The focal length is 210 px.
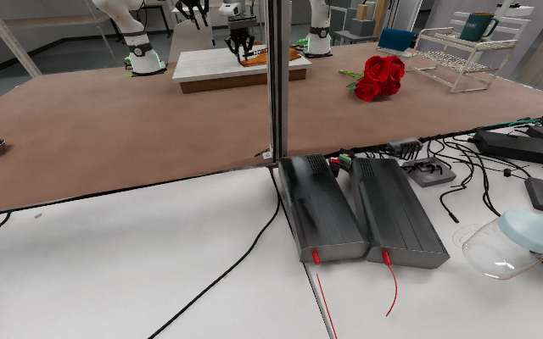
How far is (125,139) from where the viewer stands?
0.700m

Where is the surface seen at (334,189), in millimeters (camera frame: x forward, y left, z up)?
(432, -131, -41)

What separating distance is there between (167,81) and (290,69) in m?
0.650

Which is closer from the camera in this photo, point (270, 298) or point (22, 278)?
point (270, 298)

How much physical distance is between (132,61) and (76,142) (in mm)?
702

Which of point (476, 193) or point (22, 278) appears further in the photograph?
point (476, 193)

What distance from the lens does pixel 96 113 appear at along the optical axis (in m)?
0.854

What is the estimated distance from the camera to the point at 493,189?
0.493 metres

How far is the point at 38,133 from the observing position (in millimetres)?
747

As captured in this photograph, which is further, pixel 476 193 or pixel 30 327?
pixel 476 193

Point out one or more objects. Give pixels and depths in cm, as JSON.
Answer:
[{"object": "white board", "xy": [222, 61], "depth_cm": 106.9}, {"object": "white rack", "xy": [452, 34], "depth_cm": 100.6}, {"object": "red flowers", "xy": [384, 71], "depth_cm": 78.2}, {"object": "clear container", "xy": [501, 257], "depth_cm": 31.8}, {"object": "power supply", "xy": [385, 180], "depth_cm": 44.6}, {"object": "towel", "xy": [386, 37], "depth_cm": 134.8}]

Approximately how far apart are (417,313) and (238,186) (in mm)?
408

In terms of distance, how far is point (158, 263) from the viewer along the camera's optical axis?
386 millimetres

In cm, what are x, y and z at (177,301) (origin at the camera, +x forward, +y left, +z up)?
(34.0, 15.3, -21.5)

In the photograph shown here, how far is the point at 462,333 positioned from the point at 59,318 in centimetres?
60.8

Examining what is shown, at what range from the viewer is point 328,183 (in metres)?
0.445

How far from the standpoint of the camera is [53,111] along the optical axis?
878 millimetres

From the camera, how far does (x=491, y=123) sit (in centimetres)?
70.2
